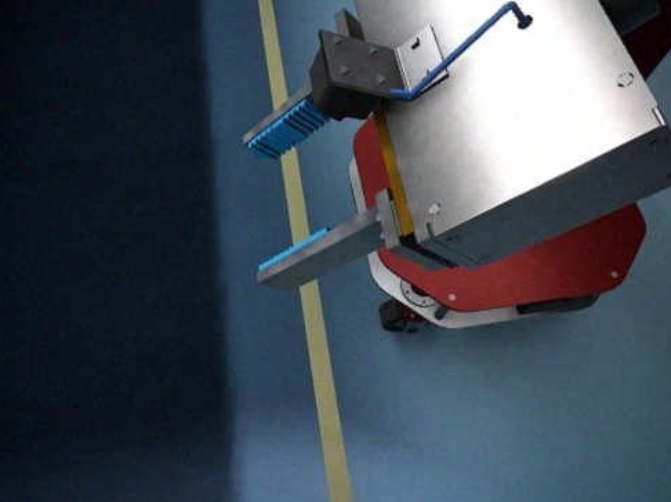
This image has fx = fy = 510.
For this image, determine the depth of pixel column 402, row 291.
=> 994 millimeters
i need the depth for pixel column 344, row 359
=> 1163 millimeters
Where along the depth axis is pixel column 467, row 461, counting from the camera?
=> 1080 millimeters
How far away does pixel column 475, row 272 sit from the point where this was shot?
=> 924 millimeters
Find the distance between pixel column 468, row 475 and the camera.
=> 1068 millimeters
distance pixel column 637, row 242 and pixel column 468, row 475
=> 576 millimeters
Is pixel column 627, row 444 less than 800 millimeters out from the lens? Answer yes or no.
=> no
How far apart are pixel column 475, row 272 and pixel column 467, row 461 in real space, point to point?
=> 436 millimeters
